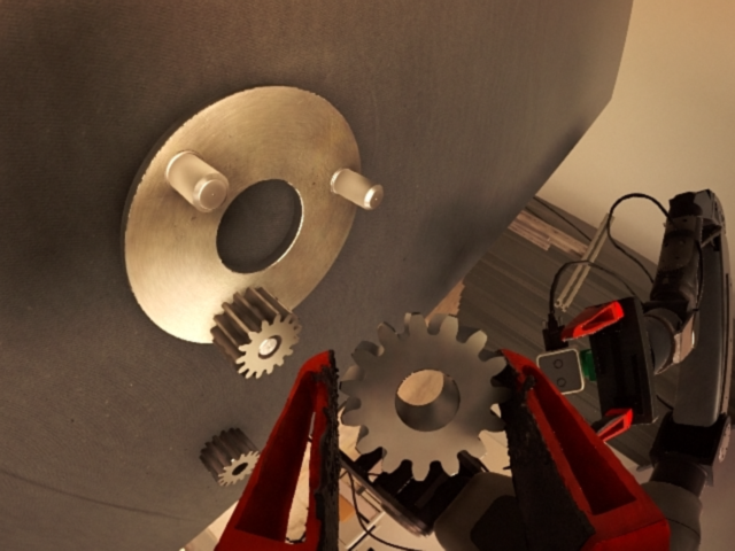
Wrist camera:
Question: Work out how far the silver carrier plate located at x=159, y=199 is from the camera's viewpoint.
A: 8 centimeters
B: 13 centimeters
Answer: B

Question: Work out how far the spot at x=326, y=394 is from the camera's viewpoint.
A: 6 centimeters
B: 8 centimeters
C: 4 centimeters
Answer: B

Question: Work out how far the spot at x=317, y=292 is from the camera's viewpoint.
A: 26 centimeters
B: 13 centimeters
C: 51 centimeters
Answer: A

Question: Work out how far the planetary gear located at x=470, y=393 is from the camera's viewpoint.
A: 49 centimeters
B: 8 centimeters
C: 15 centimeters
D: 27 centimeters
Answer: B

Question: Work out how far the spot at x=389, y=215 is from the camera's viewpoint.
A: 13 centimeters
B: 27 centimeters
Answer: B

